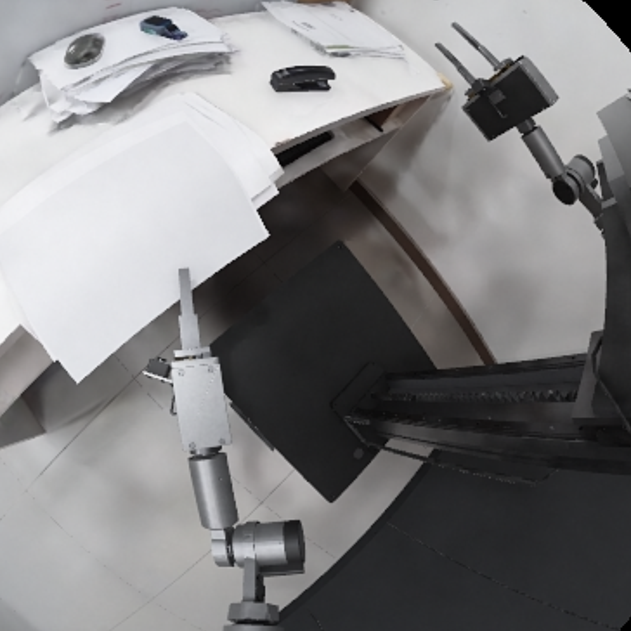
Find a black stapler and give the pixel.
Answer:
[292, 82]

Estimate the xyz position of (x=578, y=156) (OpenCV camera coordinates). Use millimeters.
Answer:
(478, -285, 375)

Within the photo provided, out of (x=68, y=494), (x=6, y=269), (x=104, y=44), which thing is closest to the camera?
(x=6, y=269)

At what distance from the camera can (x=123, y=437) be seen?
2.627 ft

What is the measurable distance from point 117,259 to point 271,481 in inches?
36.33

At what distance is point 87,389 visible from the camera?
30.85 inches

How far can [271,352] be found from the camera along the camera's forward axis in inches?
27.99

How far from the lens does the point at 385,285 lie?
1309 mm

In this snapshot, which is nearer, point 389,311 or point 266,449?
point 389,311

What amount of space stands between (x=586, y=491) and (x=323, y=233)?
128.7 cm

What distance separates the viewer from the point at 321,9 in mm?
566

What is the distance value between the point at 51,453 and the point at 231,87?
112.3cm

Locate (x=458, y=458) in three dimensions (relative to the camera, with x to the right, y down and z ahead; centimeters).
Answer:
(58.3, 54.8, 107.0)

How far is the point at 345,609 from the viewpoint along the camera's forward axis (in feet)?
2.34

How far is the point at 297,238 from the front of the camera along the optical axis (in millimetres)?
1186

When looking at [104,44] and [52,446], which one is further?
[52,446]

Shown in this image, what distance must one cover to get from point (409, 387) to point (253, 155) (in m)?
0.57

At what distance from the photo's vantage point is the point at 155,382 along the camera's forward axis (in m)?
0.88
